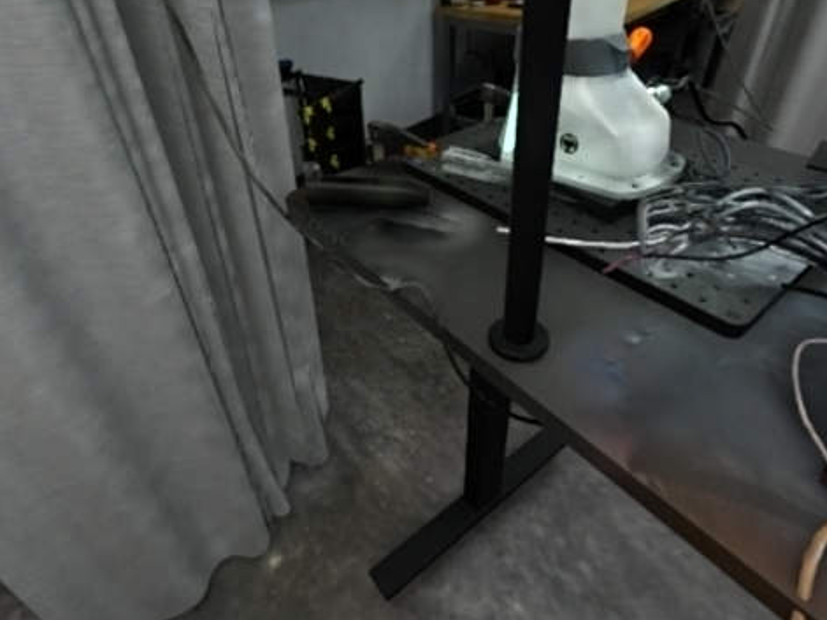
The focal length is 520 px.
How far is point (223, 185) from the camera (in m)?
0.899
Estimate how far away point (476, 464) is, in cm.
111.5
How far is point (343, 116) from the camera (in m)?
2.255
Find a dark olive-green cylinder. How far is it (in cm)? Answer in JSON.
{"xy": [322, 195], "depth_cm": 61.4}
